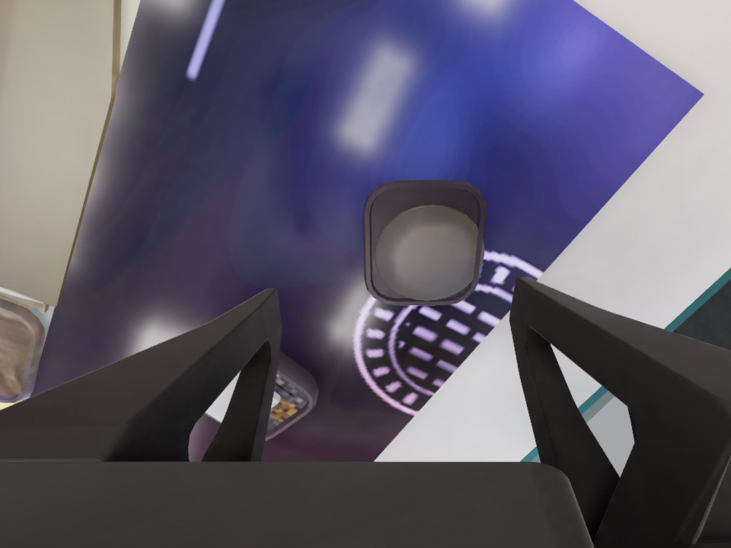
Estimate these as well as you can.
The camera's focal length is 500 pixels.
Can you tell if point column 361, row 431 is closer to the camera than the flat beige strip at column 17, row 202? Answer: no
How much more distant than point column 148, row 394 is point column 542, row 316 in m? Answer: 0.043 meters
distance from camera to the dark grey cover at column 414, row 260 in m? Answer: 0.152 meters
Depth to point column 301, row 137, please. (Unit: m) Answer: 0.138 meters
